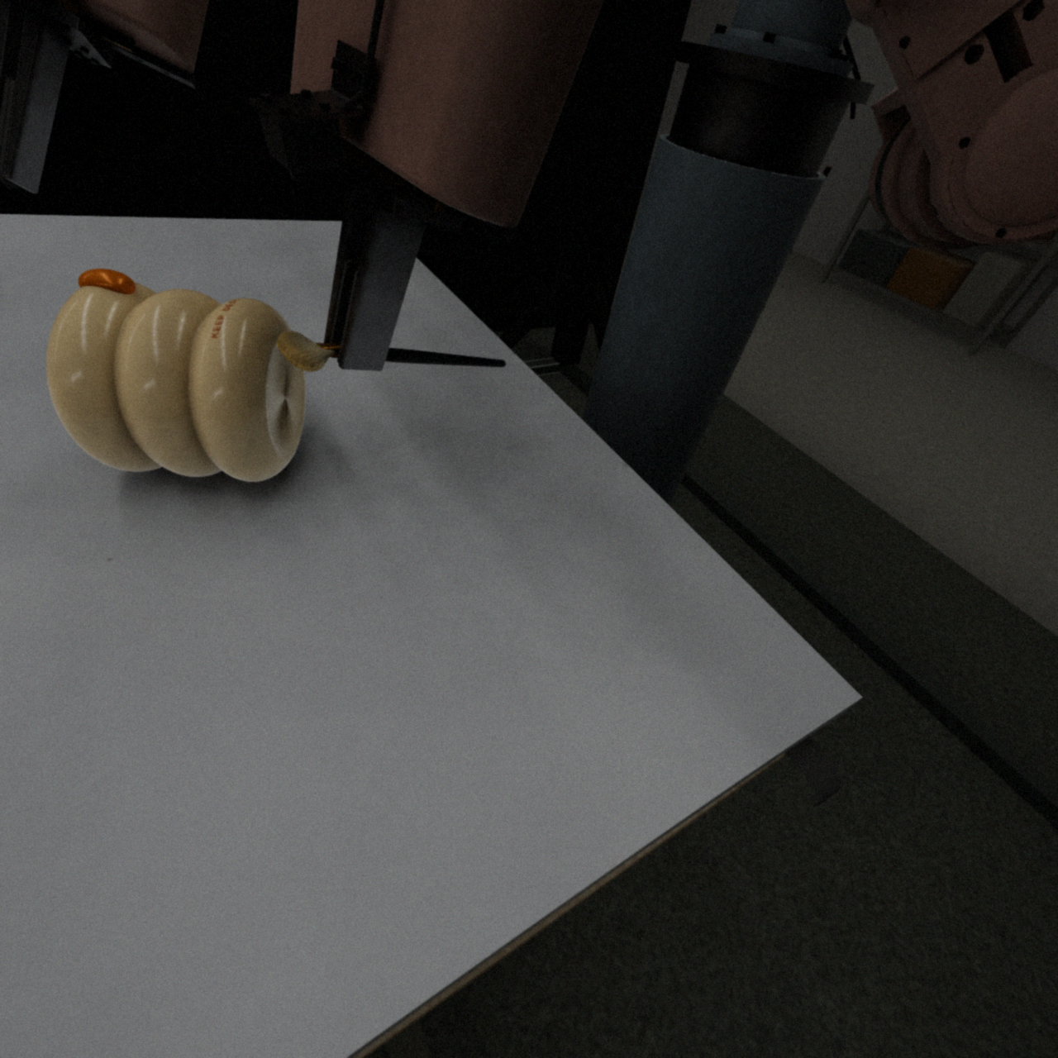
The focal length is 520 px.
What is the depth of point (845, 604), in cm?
119.9
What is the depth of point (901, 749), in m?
0.997
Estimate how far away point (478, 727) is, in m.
0.240
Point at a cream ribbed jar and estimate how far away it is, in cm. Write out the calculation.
Location: (171, 369)
Opposite edges: (158, 468), (194, 290)
Apparent span = sqrt((194 - 158)**2 + (468 - 290)**2) = 182 px
Physical span ~ 9.8 cm
Depth = focal length * physical span / apparent span = 520 * 9.8 / 182 = 28.0 cm
